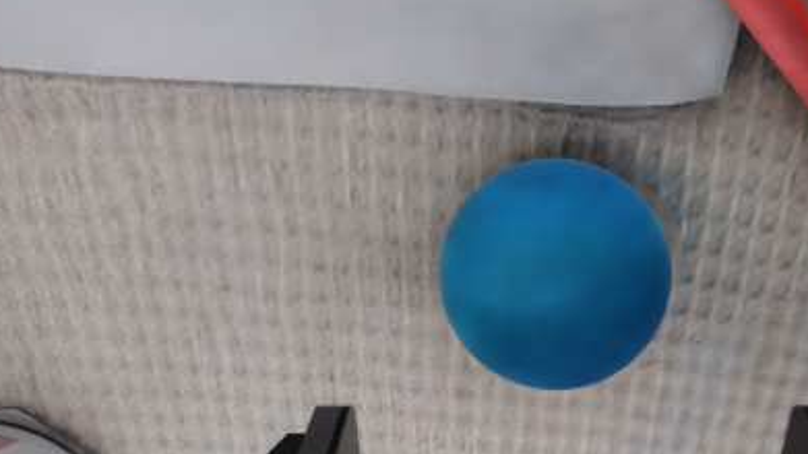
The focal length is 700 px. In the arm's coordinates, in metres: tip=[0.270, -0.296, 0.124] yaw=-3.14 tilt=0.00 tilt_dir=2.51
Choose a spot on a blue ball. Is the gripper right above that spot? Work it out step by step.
Blue ball: pixel (542, 252)
Where the gripper would land: (559, 348)
Offset right in the image ≈ -0.005 m
Offset up in the image ≈ 0.022 m
Image right, in the arm's axes = (cos(yaw), sin(yaw)) = (cos(-3.14), sin(-3.14)) = (-1.000, -0.002)
Image up, in the arm's axes = (-sin(yaw), cos(yaw)) = (0.002, -1.000)
Move = offset right · image right + offset up · image up = -0.005 · (-1.000, -0.002) + 0.022 · (0.002, -1.000) = (0.005, -0.022) m
Target = tip + move = (0.270, -0.296) + (0.005, -0.022) = (0.275, -0.318) m
Length of the move = √(0.005² + (-0.022)²) = 0.023 m
Lined up (within 0.02 m)? 0.023 ≥ 0.02, so no
